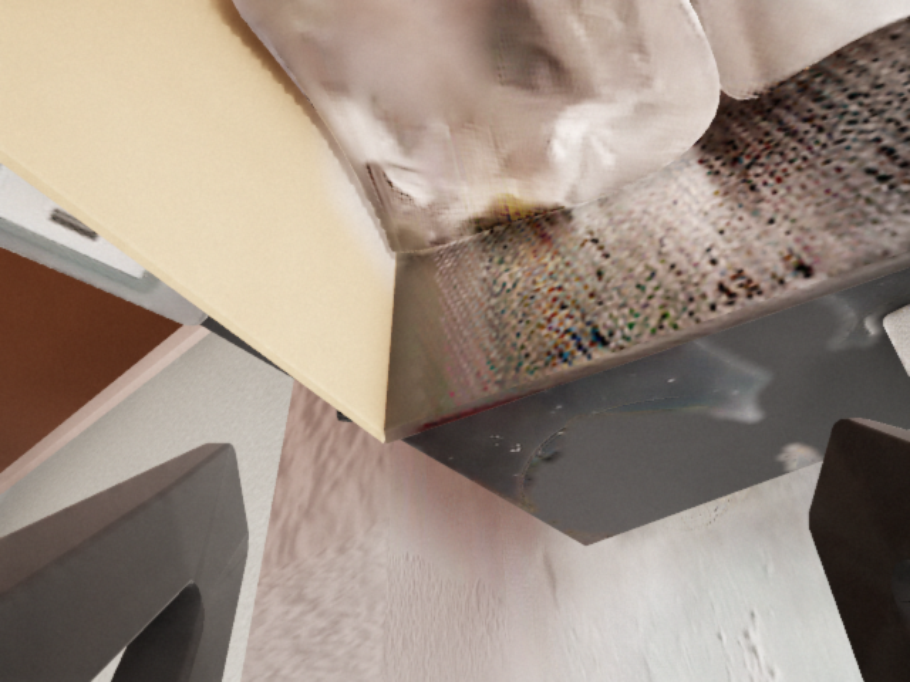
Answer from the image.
<question>Estimate how far from the lens pixel (552, 372) is. Report lengths in centimeters.</question>
<answer>14.1 cm</answer>
<question>To aim at pixel (57, 78), where should the TCP go, across and up or down? Report lengths in centimeters.</question>
<answer>left 7.1 cm, up 3.4 cm</answer>
<question>Pixel (148, 161), relative to the gripper: left side or right side?</question>
<answer>left</answer>
<question>What's the distance from my viewpoint to pixel (148, 161)? Report lengths in centimeters.</question>
<answer>12.6 cm</answer>
<question>lateral offset of pixel (552, 372) from the end effector's fingertips. Report lengths in centimeters.</question>
<answer>right 1.1 cm</answer>
<question>Forward gap along the approach axis between gripper tips and pixel (57, 78)? Report lengths in centimeters.</question>
<answer>5.9 cm</answer>
<question>In this camera frame, is pixel (148, 161) above or below where the gripper is pointing, i.e. should it move up or down?</question>
<answer>up</answer>
